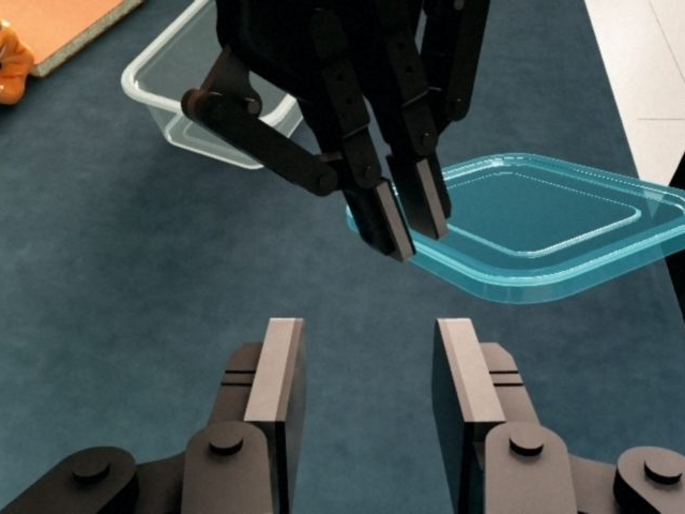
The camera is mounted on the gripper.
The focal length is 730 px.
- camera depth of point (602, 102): 22 inches.
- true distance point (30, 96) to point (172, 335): 10 inches.
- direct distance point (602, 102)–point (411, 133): 13 inches.
